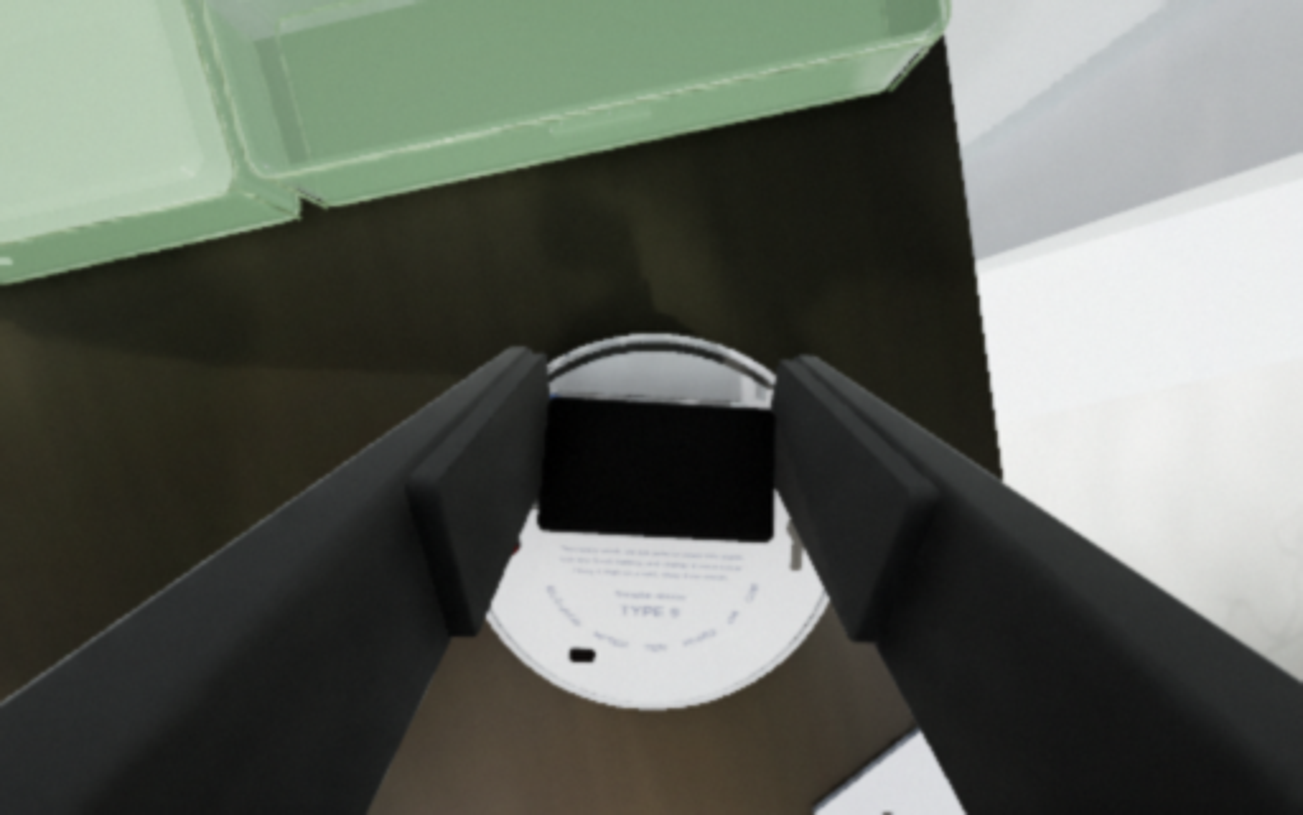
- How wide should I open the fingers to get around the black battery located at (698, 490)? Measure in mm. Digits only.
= 25
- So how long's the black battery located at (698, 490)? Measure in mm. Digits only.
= 43
